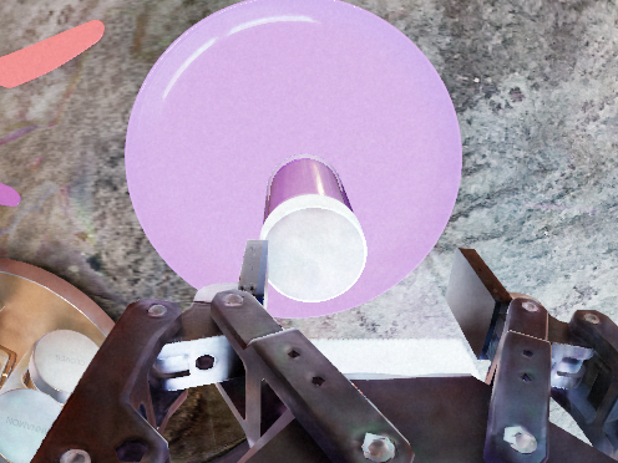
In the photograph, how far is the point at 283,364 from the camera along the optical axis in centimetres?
8.9

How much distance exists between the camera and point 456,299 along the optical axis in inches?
6.31

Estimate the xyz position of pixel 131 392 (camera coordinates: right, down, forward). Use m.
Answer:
(-0.034, 0.031, 0.085)

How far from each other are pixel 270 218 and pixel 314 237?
1.9 centimetres

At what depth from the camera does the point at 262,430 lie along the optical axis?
10.1cm

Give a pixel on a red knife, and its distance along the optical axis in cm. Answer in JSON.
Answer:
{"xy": [47, 56], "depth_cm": 24.1}

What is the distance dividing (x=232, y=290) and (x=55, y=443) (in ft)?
0.200

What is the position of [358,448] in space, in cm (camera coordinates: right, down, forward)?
(0.8, 3.4, 7.1)

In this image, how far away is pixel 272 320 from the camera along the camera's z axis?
0.361 feet

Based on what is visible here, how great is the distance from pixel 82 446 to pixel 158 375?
0.044 m

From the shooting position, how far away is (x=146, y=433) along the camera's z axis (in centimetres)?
7.5

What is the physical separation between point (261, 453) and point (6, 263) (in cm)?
27.6

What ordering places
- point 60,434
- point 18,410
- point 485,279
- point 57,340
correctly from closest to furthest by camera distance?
1. point 60,434
2. point 485,279
3. point 18,410
4. point 57,340

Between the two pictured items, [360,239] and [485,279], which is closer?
[485,279]

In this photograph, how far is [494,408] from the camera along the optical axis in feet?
0.270

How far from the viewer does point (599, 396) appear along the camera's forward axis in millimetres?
114

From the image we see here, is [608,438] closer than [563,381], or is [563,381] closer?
[608,438]

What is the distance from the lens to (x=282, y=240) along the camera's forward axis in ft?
0.633
